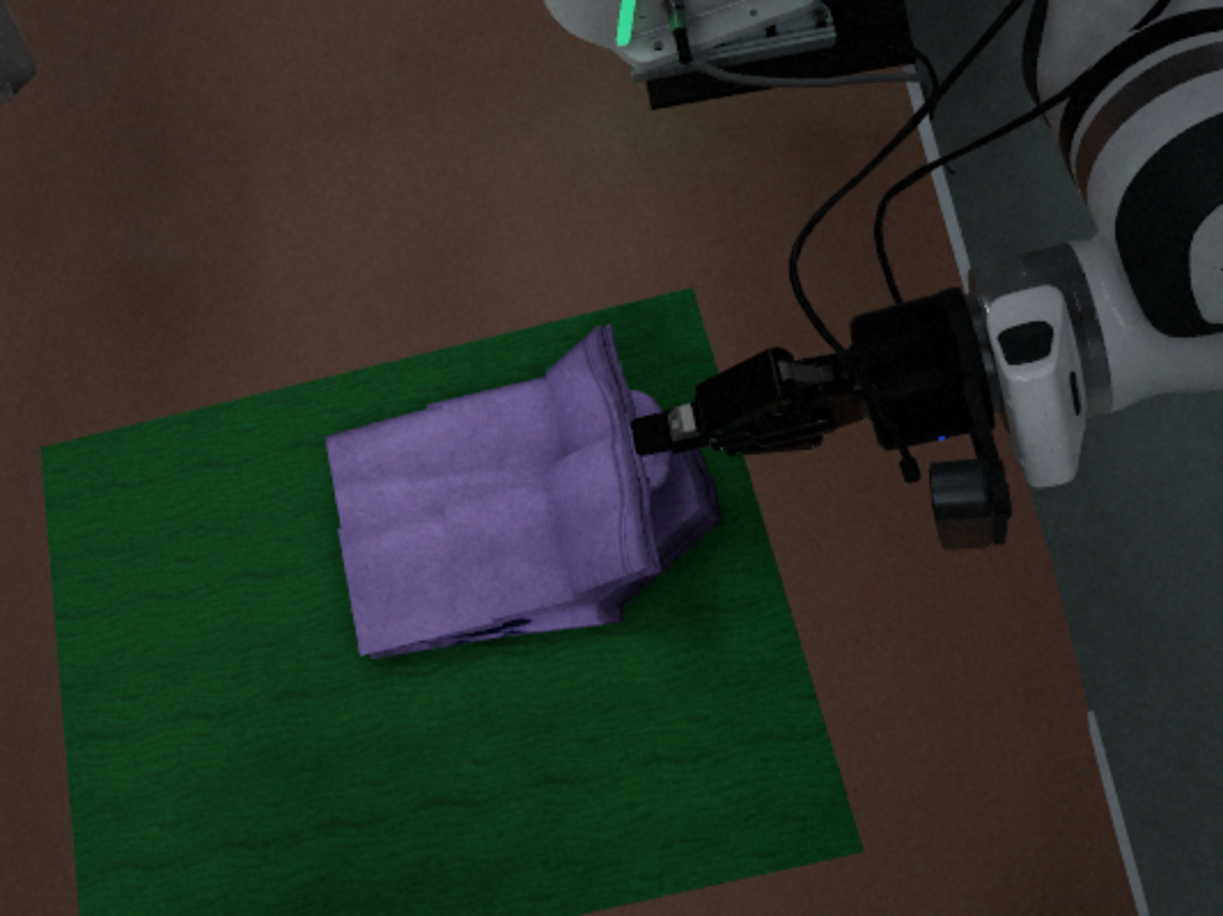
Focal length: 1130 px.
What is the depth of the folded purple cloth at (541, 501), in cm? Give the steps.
True size ≈ 21.1 cm
Edge pixels: (346, 580), (664, 452)
Size in the image = √((664 - 346)² + (580 - 452)²) = 343 px
Depth = focal length · true size / size in the image = 1130 · 21.1 / 343 = 69.5 cm
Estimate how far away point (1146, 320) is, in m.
0.518
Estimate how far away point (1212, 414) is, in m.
1.518
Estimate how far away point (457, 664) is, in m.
0.690
